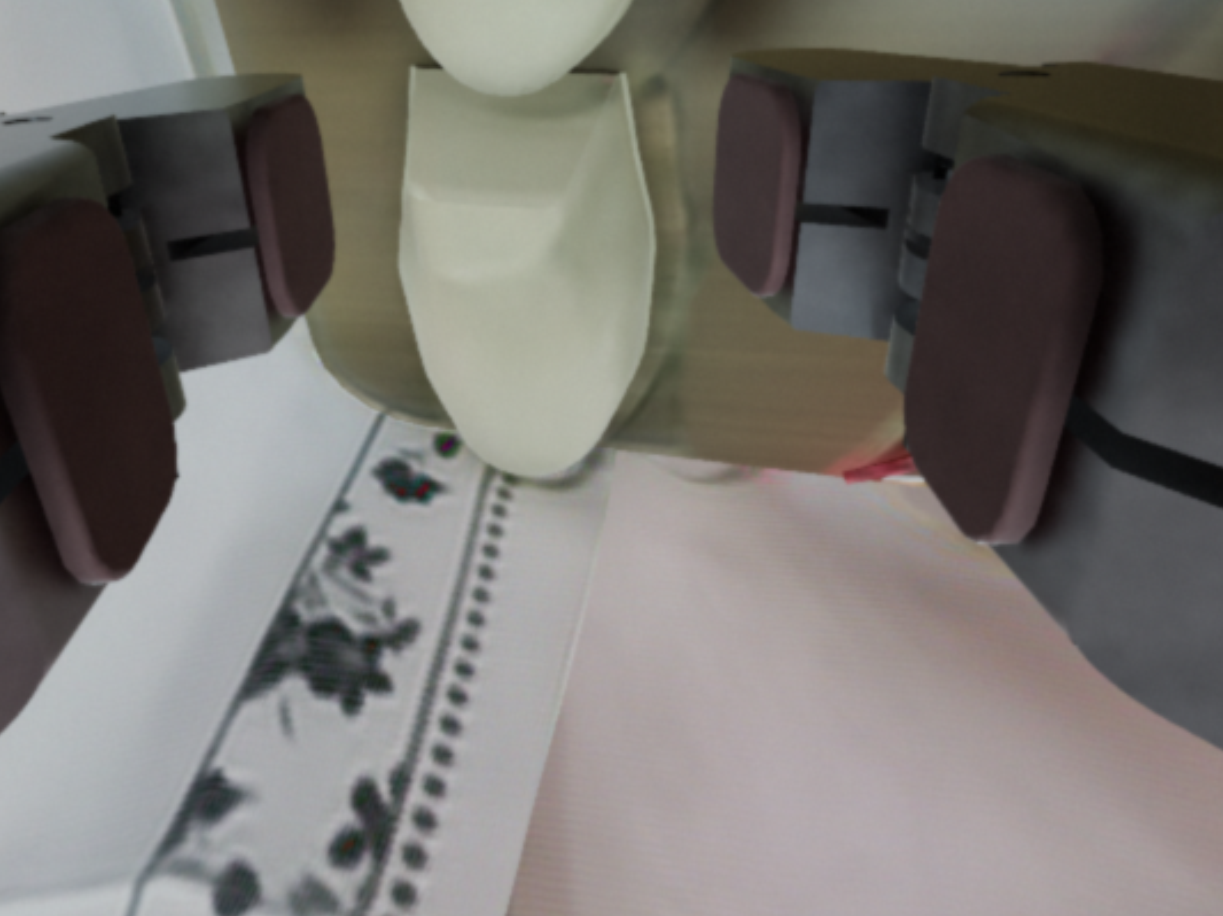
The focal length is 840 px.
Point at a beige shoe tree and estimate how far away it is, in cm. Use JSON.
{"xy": [563, 189], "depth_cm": 19.4}
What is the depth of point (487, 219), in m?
0.197
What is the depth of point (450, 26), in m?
0.186
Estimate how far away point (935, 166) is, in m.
0.098
